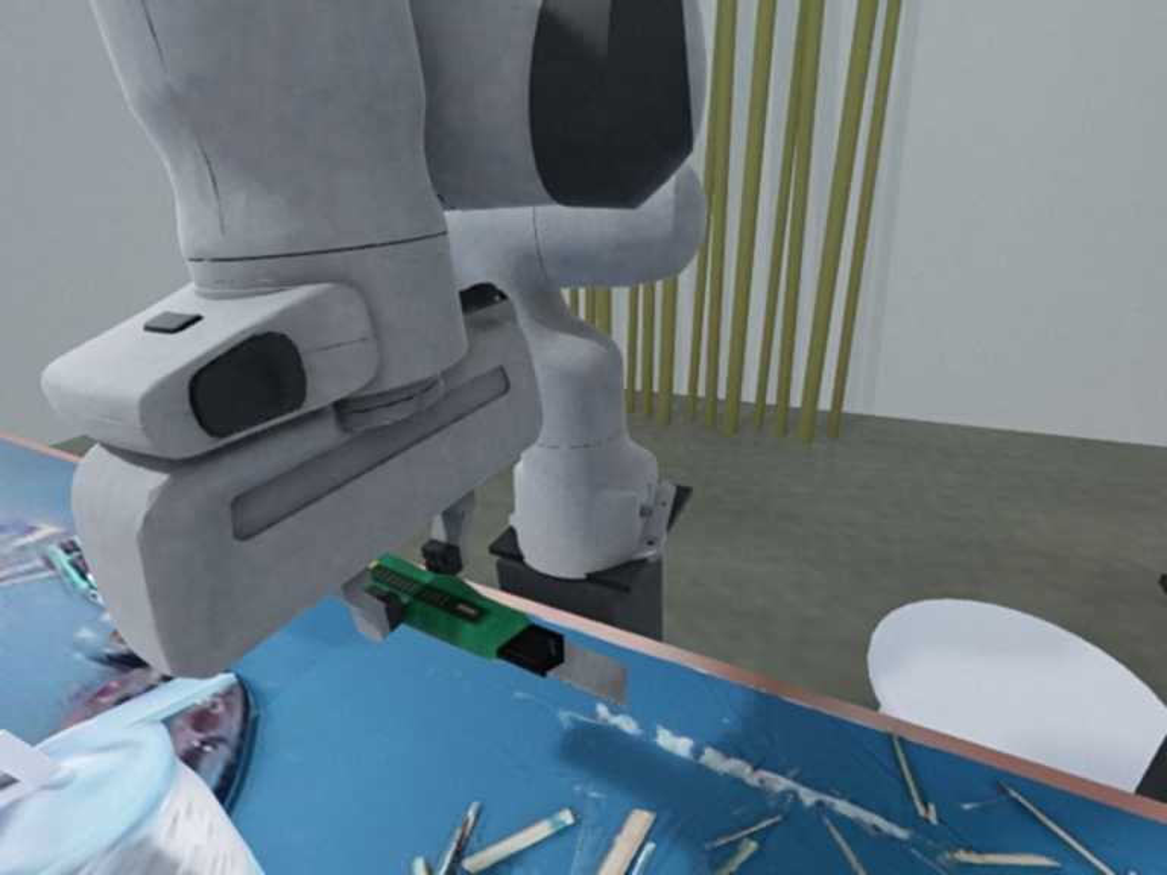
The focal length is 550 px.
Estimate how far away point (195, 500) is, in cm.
15.1
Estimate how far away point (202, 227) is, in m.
0.162
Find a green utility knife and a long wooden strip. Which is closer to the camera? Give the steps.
Green utility knife: at (444, 605), depth ≈ 25.1 cm
Long wooden strip: at (629, 839), depth ≈ 33.3 cm
Depths: 25.1 < 33.3
Answer: green utility knife
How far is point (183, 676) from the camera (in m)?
0.166
